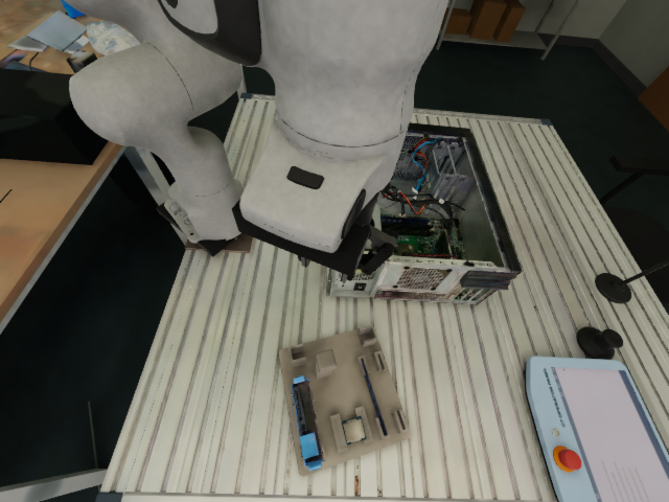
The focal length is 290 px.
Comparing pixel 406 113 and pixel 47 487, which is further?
pixel 47 487

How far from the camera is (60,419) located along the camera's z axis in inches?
45.70

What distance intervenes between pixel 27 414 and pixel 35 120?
3.838 ft

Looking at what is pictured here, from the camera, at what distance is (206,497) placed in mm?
469

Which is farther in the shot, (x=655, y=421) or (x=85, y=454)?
(x=85, y=454)

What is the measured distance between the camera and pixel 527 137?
1.061 meters

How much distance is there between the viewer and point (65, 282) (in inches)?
57.56

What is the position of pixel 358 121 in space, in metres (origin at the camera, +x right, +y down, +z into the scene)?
(0.012, -0.068, 0.152)

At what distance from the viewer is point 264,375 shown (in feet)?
1.873

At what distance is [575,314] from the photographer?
0.693 m

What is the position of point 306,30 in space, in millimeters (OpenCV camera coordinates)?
(-12, -92, 121)

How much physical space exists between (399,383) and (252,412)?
293 mm

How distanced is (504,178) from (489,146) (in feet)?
0.508

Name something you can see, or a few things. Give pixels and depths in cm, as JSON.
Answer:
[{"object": "silver processor chip", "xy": [354, 429], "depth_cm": 51.6}, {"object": "disk drive", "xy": [310, 456], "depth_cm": 37.9}]

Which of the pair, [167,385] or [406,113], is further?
[167,385]

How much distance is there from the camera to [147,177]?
119.0cm

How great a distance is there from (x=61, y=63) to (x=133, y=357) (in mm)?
1273

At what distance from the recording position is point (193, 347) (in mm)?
589
